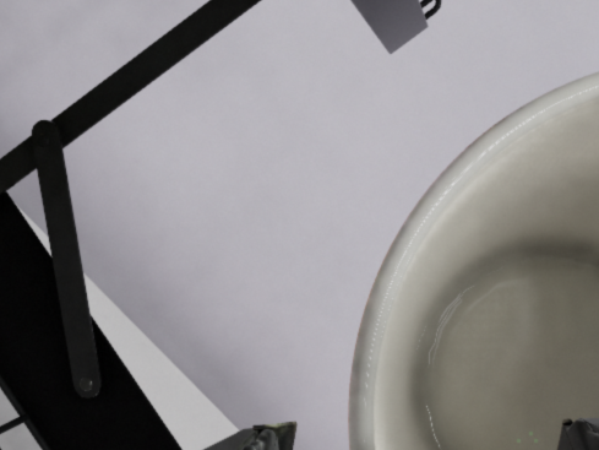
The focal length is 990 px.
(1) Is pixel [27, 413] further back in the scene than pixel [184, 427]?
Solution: Nope
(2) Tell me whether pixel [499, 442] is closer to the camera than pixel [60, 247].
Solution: Yep
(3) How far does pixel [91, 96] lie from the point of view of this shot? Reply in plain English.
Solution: Pixel [91, 96] appears at a camera distance of 39.8 centimetres.
